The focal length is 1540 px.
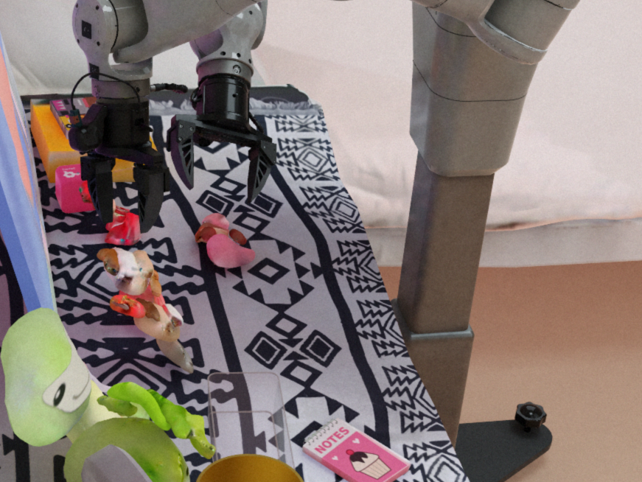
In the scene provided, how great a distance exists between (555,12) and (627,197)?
134.3cm

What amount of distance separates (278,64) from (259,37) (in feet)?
4.26

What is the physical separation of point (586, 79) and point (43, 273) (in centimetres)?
182.8

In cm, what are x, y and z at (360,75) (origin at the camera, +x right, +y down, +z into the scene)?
(8.8, -37.3, 347.9)

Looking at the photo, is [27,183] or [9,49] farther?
[9,49]

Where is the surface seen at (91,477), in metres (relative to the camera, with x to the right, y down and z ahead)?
(-0.243, 0.250, 1.637)

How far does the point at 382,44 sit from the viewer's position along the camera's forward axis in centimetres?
364.7

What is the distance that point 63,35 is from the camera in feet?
11.00

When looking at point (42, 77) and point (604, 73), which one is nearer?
point (42, 77)

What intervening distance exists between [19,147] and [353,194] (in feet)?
3.18

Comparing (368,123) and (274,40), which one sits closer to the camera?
(368,123)

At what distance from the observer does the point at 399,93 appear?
3434 millimetres

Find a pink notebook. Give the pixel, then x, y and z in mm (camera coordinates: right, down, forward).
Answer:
(346, 462), at (34, 288, 2006)

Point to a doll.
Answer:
(218, 245)

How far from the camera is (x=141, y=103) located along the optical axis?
1978 mm

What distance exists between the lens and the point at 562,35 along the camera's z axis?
3836mm

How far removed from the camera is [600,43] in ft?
12.53

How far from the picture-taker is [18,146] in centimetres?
232.5

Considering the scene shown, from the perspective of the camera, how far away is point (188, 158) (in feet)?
6.89
